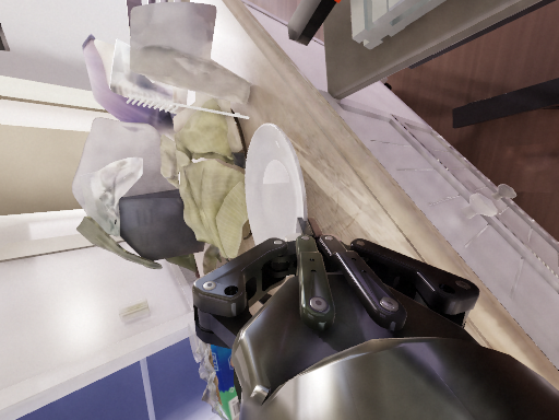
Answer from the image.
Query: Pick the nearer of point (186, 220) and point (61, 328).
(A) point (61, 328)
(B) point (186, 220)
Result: B
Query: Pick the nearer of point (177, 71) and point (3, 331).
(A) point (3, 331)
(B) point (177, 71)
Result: B
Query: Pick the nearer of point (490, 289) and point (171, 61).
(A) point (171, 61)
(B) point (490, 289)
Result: B
